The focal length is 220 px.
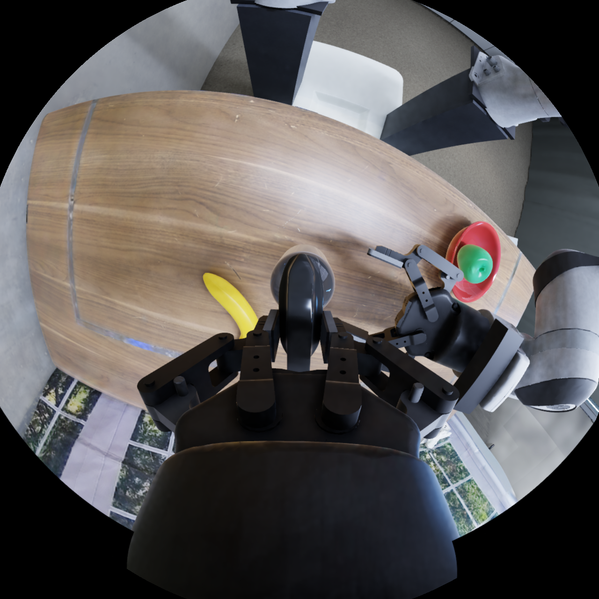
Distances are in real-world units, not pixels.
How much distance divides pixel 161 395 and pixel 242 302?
0.870ft

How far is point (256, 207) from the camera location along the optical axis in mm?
298

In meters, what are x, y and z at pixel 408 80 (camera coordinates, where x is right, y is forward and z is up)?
(0.681, 0.763, 1.369)

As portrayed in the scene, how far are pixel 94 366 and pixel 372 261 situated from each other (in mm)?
711

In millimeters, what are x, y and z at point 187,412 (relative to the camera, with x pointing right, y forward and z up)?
(-38, 61, -39)

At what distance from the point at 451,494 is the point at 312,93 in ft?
4.919

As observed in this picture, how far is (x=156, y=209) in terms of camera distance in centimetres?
27.6

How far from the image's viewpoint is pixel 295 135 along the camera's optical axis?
0.257m

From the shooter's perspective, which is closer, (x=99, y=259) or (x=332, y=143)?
(x=332, y=143)

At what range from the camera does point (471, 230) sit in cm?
32.0

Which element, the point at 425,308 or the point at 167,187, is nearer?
the point at 425,308

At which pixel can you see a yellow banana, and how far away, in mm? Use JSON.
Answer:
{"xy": [242, 317], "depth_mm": 331}

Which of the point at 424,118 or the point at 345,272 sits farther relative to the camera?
the point at 424,118

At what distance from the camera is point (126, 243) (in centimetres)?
28.8

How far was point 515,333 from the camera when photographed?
120 millimetres

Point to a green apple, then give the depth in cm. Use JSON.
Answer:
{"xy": [470, 260], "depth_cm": 29.9}

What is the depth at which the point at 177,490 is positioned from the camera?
2.1 cm

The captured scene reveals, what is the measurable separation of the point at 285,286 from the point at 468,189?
1.713 m

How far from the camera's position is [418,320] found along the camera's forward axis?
209 millimetres
